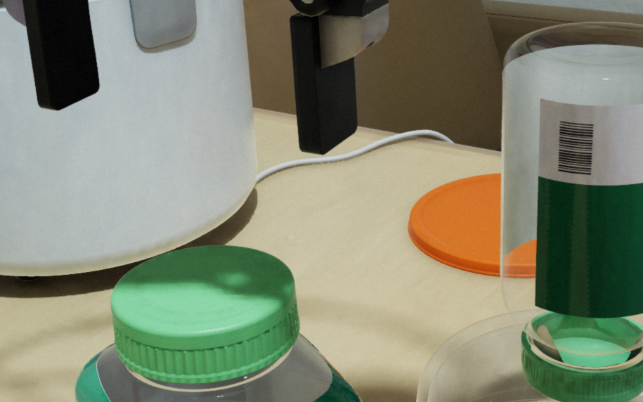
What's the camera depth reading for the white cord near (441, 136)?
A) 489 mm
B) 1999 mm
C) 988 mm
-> C
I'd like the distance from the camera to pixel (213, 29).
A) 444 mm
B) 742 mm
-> B
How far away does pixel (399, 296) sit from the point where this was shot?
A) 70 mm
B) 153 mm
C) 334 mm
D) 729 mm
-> D
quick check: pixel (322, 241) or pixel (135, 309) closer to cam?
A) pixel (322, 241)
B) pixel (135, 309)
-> B
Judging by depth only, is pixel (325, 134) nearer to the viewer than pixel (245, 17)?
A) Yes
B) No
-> A
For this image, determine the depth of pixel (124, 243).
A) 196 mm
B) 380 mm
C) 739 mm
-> C
